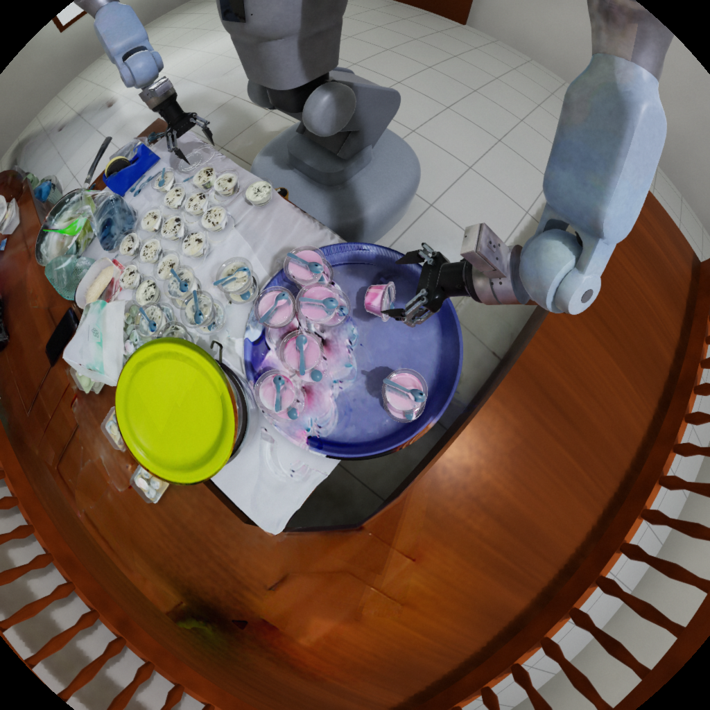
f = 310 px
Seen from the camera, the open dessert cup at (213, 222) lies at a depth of 63.8 cm.
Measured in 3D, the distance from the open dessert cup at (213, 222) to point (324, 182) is 39.1 cm.
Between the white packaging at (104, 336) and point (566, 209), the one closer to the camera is point (566, 209).
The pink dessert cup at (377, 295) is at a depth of 58.2 cm.
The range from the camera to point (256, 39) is 33.3 cm.
